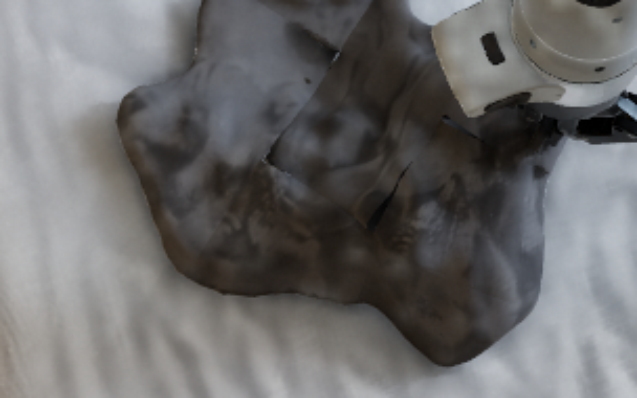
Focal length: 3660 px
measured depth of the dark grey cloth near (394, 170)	2.49 m
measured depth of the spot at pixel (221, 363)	2.56 m
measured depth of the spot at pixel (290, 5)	2.58 m
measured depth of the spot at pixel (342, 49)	2.57 m
